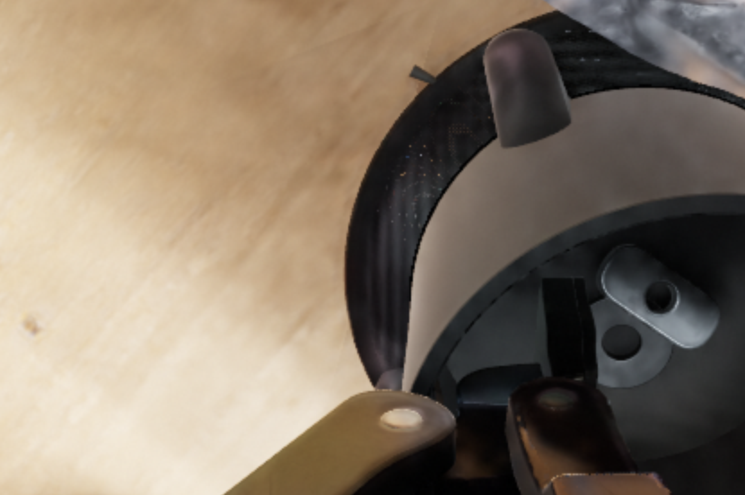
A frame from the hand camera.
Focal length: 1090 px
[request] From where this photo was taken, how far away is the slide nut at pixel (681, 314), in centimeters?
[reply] Looks like 19.6 centimeters.
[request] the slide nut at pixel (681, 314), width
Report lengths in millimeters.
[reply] That'd be about 11 millimeters.
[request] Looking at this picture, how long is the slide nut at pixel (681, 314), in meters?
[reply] I make the slide nut at pixel (681, 314) about 0.025 meters.
